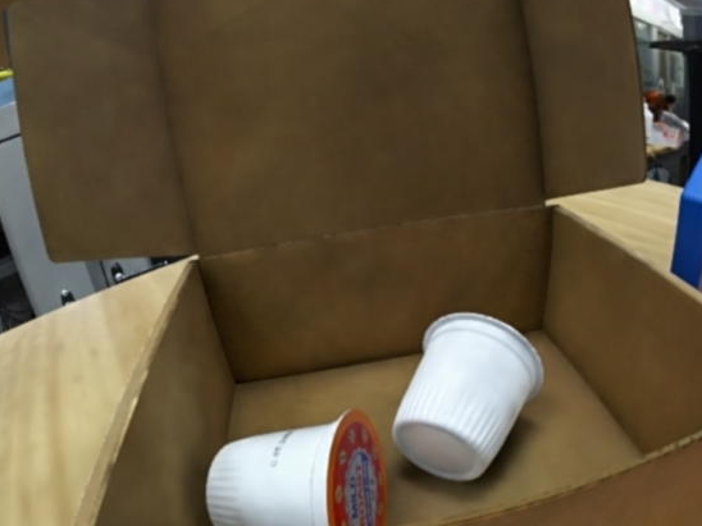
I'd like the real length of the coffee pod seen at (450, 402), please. 5.9 centimeters
